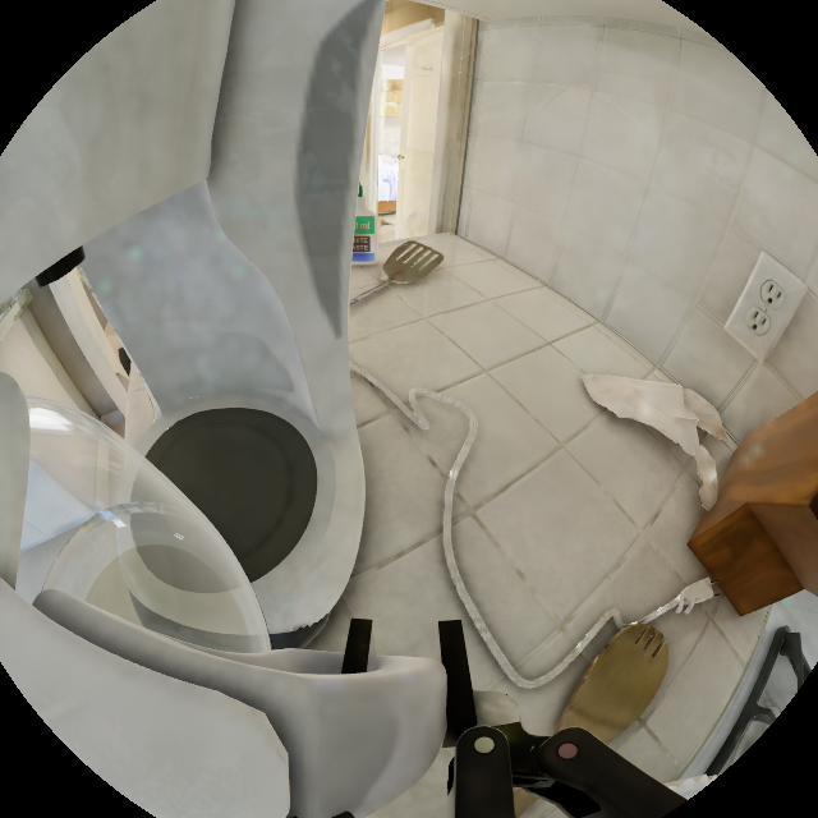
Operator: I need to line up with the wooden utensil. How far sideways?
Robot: 15.2cm right
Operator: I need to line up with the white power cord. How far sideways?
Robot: 23.3cm right
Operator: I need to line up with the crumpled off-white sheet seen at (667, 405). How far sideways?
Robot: 28.1cm right
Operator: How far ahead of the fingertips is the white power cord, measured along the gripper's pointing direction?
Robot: roughly 5.0cm
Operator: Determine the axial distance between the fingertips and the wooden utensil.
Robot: roughly 1.7cm
